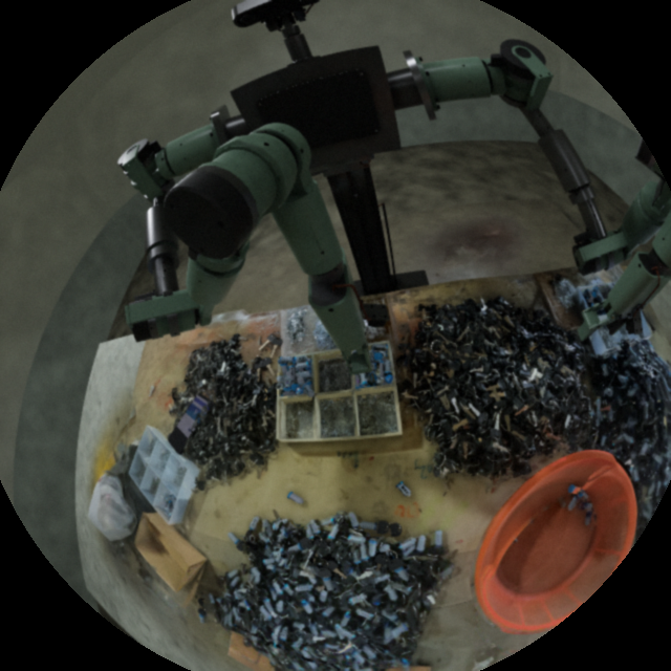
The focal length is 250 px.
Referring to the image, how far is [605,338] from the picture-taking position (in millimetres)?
357

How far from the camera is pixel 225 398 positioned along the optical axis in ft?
1.784

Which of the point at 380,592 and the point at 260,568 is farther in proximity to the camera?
the point at 260,568

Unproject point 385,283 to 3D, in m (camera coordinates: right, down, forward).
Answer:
(0.242, -0.252, 1.188)

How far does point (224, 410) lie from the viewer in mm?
523

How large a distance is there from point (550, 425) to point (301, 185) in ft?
1.774

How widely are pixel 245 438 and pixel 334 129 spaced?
2.165 ft

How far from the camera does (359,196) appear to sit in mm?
776

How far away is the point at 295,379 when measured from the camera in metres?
0.504

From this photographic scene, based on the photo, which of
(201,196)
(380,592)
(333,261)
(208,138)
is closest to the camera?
(201,196)

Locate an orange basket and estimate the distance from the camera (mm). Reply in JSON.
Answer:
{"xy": [545, 525], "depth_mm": 251}

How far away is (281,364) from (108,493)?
66.1 cm

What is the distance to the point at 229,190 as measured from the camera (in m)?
0.104

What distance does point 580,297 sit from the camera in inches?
15.69

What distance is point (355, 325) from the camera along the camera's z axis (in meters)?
0.279

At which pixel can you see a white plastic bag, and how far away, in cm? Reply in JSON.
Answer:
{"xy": [107, 490], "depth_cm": 40.0}

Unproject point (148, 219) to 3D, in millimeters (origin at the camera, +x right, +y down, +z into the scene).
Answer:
(-378, -234, 372)

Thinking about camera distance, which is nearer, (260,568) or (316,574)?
(316,574)

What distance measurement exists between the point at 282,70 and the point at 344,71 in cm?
10.5
